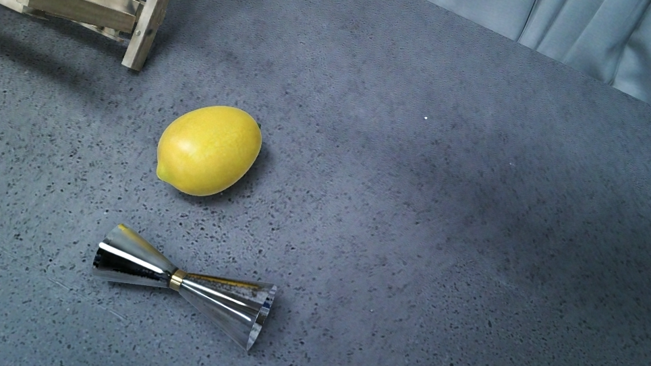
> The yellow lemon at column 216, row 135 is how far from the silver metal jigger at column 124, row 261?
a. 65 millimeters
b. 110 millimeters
b
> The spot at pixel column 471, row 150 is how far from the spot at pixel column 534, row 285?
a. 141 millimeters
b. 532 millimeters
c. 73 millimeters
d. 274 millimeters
a
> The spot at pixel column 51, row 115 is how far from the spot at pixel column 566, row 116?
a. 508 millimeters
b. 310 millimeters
a
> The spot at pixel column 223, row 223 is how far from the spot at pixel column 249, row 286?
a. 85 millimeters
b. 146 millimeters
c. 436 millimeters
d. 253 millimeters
a
